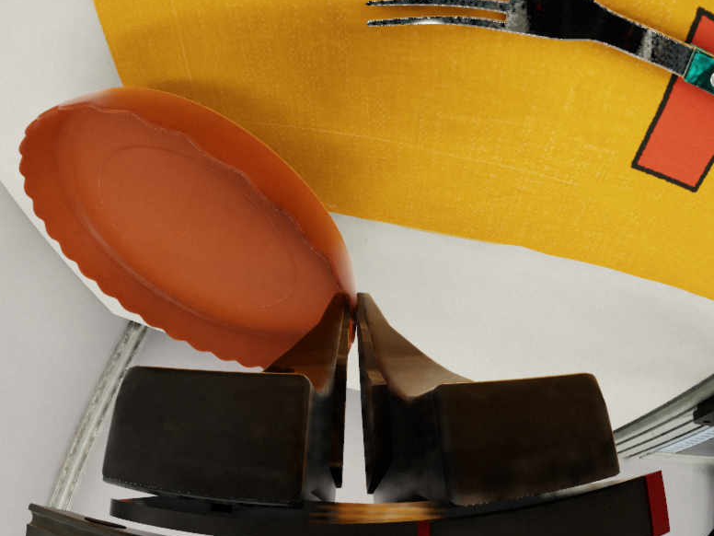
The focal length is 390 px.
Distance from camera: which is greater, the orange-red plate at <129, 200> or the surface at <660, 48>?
orange-red plate at <129, 200>
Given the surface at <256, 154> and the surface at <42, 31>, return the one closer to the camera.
surface at <256, 154>
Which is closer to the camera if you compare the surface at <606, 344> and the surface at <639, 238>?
surface at <639, 238>
